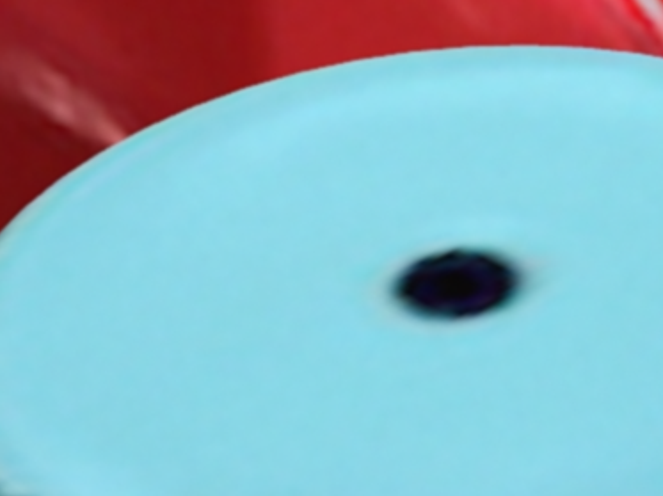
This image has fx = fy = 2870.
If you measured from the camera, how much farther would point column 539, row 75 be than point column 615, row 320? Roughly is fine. Approximately 5 centimeters.
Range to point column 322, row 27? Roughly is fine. Approximately 44 centimeters.
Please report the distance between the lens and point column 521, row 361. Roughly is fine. Approximately 29 centimeters.
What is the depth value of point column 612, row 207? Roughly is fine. Approximately 32 centimeters.
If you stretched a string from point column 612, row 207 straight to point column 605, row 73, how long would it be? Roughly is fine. Approximately 3 centimeters.
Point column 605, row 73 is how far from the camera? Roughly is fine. Approximately 34 centimeters.
